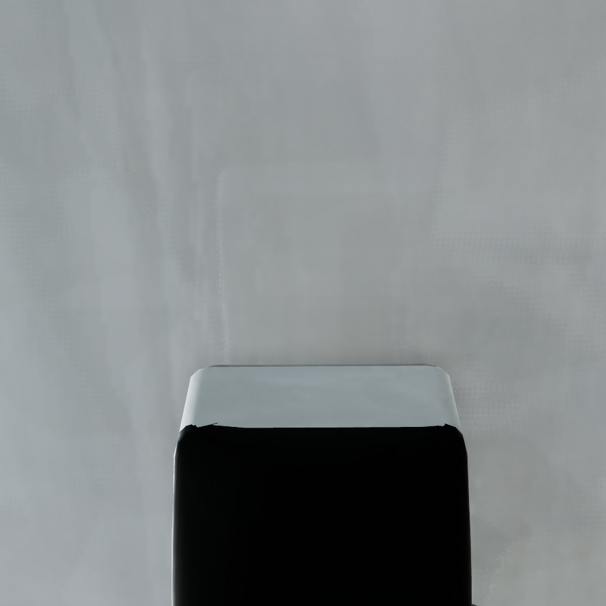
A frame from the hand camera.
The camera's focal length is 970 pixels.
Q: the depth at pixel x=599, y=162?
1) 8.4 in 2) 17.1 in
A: 1
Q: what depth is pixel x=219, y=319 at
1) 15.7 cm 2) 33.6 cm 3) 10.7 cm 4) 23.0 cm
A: 4
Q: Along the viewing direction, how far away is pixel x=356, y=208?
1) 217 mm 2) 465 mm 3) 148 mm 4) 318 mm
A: 1
